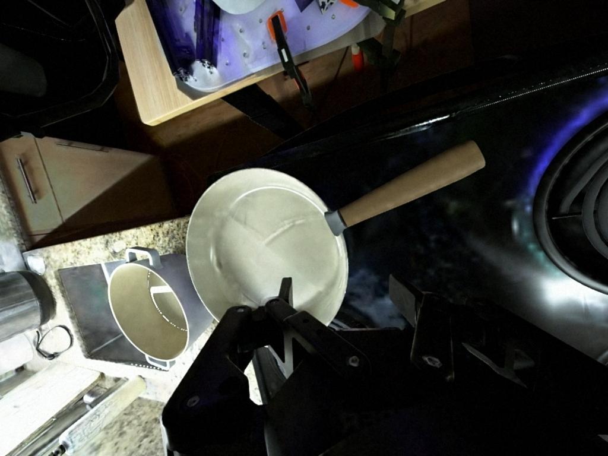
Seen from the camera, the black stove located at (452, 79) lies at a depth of 29cm.
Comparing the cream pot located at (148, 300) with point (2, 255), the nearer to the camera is the cream pot located at (148, 300).
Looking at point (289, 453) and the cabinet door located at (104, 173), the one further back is the cabinet door located at (104, 173).
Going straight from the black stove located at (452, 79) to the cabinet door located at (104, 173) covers 165cm.
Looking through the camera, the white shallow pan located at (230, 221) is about 37cm away.
